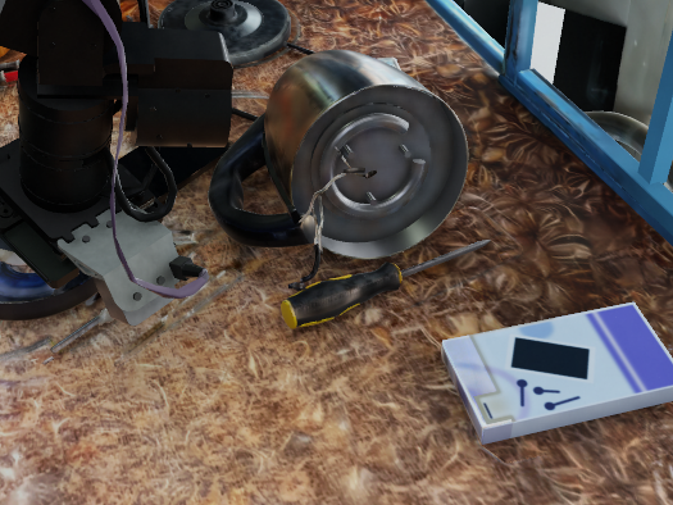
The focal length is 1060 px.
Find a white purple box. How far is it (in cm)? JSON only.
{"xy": [610, 347], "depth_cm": 81.5}
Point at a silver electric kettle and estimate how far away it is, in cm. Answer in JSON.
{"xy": [372, 167], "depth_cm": 87.0}
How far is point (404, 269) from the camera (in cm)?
88.2
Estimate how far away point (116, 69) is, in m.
0.62
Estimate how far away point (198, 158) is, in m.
0.99
